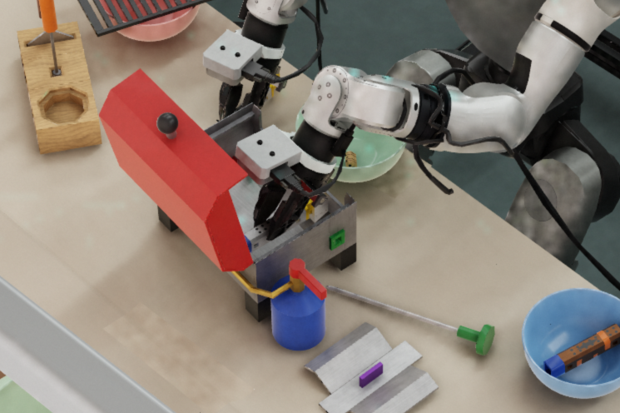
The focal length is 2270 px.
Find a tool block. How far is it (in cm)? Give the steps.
Pixel: (68, 103)
Edge pixels: (28, 93), (90, 81)
Span in the image = sqrt((90 - 28)**2 + (93 - 81)**2) = 63 px
True span ~ 7.3 cm
Distance from the camera = focal length * true span / span in the image = 2270 * 7.3 / 63 = 263.0 cm
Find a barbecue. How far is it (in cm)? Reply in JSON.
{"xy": [148, 139], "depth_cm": 231.1}
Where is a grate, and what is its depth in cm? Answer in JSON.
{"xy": [126, 12], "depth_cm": 267.2}
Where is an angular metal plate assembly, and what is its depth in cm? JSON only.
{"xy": [369, 368], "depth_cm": 241.4}
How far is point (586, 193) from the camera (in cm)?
270.9
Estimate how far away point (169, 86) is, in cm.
268.0
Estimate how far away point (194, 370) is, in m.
2.415
